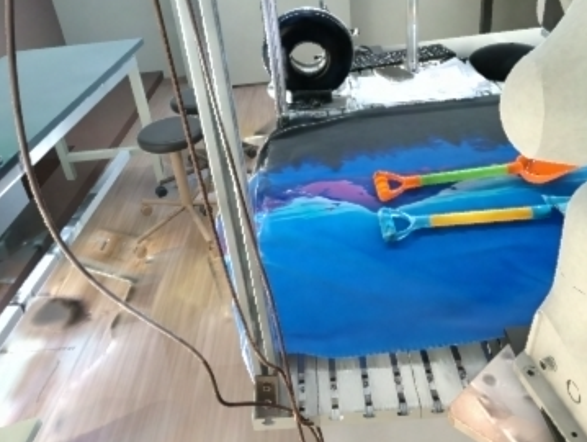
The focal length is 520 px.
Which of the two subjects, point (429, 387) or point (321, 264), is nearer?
point (429, 387)

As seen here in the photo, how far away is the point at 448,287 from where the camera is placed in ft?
2.565

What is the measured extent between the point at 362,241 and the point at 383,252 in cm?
4.7

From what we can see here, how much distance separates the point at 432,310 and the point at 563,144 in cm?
37.7

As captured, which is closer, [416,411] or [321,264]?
[416,411]

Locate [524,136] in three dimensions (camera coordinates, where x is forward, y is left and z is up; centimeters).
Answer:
(43.6, -20.0, 7.5)

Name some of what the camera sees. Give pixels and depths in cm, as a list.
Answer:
- blue-yellow shovel (443,218): 89.1 cm

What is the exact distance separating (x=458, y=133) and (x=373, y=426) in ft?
2.286

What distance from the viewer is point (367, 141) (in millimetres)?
1196

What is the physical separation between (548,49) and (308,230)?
577 mm

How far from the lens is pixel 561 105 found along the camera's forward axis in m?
0.405

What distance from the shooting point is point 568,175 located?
0.986m

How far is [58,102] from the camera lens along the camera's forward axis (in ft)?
5.478

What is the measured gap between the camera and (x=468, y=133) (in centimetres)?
117.4

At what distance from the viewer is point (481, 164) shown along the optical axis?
3.465 ft

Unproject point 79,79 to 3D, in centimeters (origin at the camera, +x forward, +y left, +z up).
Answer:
(185.6, 78.8, 53.2)

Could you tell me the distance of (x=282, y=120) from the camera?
1291mm
